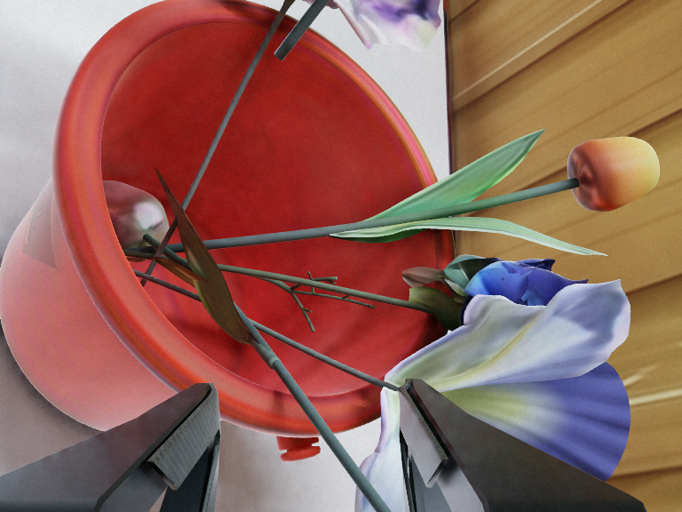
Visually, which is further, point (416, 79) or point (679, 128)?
point (416, 79)

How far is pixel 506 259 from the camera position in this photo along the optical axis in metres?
0.625

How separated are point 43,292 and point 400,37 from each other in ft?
0.618

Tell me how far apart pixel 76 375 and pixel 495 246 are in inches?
14.88

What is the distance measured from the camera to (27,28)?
46.8 cm

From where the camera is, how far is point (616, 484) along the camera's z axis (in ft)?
1.614

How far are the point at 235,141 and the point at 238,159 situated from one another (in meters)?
0.014

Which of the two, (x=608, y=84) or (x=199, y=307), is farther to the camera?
(x=608, y=84)

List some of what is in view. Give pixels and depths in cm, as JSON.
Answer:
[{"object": "blue rose", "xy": [482, 272], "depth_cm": 34.1}, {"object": "orange tulip", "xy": [617, 177], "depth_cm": 37.2}]

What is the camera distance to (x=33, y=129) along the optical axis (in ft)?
1.470

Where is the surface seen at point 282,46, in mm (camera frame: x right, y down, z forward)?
(-19, -68, 258)

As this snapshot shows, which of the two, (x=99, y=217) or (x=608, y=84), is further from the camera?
(x=608, y=84)

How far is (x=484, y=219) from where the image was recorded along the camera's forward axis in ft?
1.256

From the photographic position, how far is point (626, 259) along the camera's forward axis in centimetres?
53.6

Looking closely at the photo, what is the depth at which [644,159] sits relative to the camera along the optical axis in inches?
14.80

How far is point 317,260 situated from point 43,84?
7.52 inches

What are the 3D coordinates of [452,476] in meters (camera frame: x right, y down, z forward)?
(0.017, 0.033, 0.121)

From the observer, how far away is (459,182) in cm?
38.7
